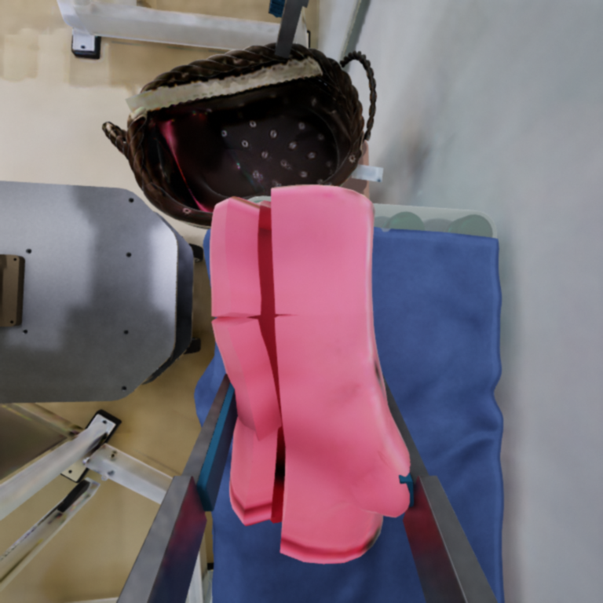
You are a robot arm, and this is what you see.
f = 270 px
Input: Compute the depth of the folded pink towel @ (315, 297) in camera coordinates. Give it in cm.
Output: The depth is 9.4 cm.
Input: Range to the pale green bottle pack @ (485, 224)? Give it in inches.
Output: The pale green bottle pack @ (485, 224) sits about 9.1 in away.
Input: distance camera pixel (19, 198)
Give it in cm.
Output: Close to 64.7 cm.
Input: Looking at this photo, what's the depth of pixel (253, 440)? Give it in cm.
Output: 11.0 cm, roughly.
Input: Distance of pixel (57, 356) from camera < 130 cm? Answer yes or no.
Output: Yes
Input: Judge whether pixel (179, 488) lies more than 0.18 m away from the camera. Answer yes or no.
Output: No
